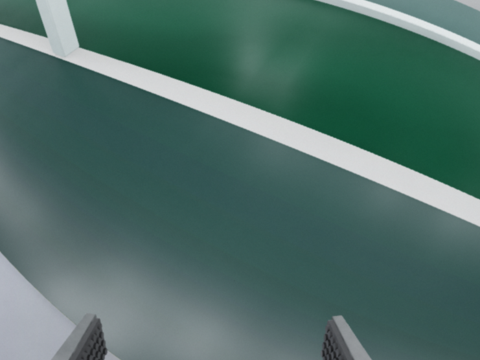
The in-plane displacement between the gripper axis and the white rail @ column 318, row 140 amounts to 5 inches right and 2 inches up.
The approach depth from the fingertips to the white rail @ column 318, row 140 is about 11 inches.
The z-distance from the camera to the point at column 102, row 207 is 13 inches.
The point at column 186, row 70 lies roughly 17 inches from the fingertips.
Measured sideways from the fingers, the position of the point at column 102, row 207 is 5 inches left.
